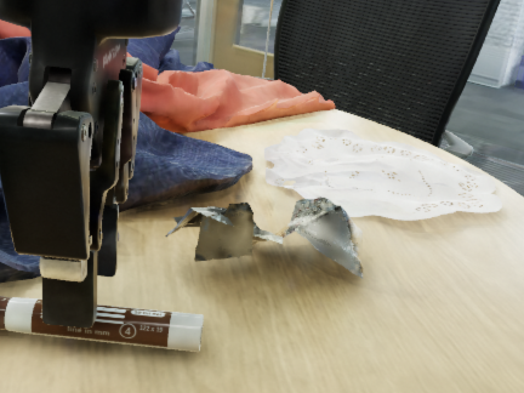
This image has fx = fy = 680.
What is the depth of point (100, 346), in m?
0.330
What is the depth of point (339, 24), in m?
1.361
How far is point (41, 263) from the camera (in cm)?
27.2
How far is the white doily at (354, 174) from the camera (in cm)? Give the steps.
True span ≈ 21.2 cm
Opposite edges: (264, 153), (499, 208)
Apparent span = √((499 - 264)² + (208 - 153)²) = 241 px
Depth = focal length · true span / apparent span = 680 · 21.2 / 241 = 59.8 cm
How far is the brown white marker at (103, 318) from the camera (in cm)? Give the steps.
True span ≈ 1.7 cm
Opposite edges: (101, 341), (105, 305)
Apparent span = √((105 - 101)² + (341 - 305)²) = 36 px
Depth = focal length · true span / apparent span = 680 · 1.7 / 36 = 32.1 cm
